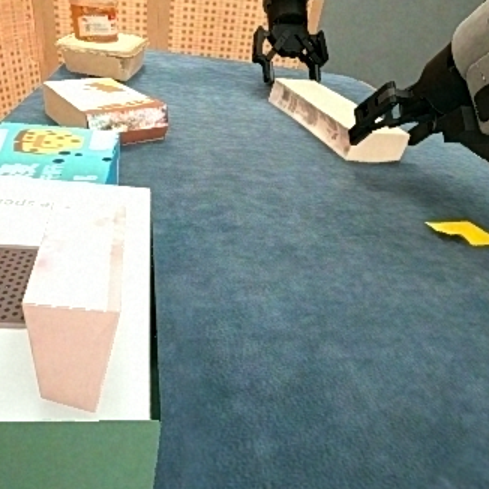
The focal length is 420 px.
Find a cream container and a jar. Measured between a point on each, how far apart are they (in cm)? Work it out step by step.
Cream container: at (110, 69), depth: about 80.5 cm
Jar: at (99, 26), depth: about 80.0 cm
Difference in the image plane: about 8.3 cm
Depth difference = 80.5 - 80.0 = 0.5 cm
Straight-line distance = sqrt(difference in the image plane^2 + depth difference^2) = sqrt(8.3^2 + 0.5^2) = 8.3 cm
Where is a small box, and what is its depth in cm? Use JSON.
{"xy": [71, 287], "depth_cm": 11.1}
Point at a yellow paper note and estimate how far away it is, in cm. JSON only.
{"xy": [485, 237], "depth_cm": 44.5}
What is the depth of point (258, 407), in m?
0.250
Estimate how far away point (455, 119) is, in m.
0.409
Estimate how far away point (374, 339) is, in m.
0.306
